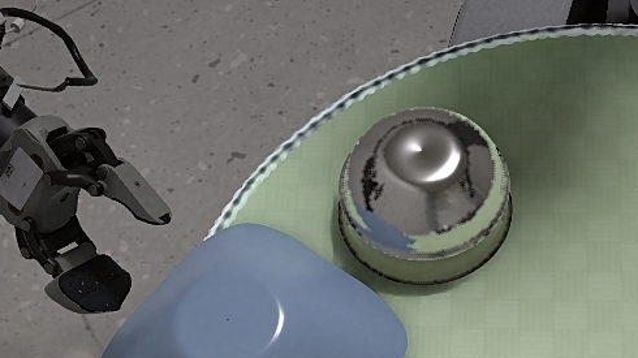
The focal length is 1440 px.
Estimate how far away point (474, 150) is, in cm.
98.9
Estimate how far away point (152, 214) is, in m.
0.92
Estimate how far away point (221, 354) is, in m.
0.95
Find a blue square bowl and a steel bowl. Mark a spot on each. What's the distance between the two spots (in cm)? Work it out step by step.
Blue square bowl: at (214, 339), depth ≈ 95.6 cm
Steel bowl: at (405, 198), depth ≈ 97.9 cm
Difference in the image plane ≈ 16.1 cm
Depth difference = 97.9 - 95.6 = 2.3 cm
Straight-line distance = √(difference in the image plane² + depth difference²) = √(16.1² + 2.3²) = 16.3 cm
